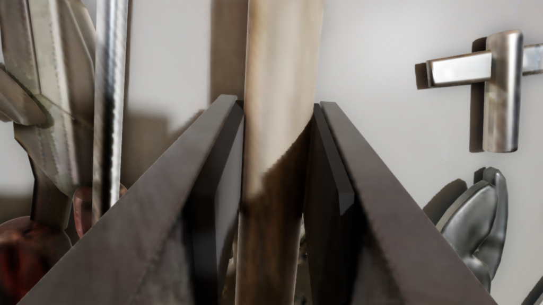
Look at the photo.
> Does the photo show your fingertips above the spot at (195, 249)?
yes
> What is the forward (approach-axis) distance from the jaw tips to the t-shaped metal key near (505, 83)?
2.2 cm
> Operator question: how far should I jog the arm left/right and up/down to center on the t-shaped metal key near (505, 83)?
right: 7.1 cm; up: 1.1 cm
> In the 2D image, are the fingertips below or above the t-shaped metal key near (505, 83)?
below
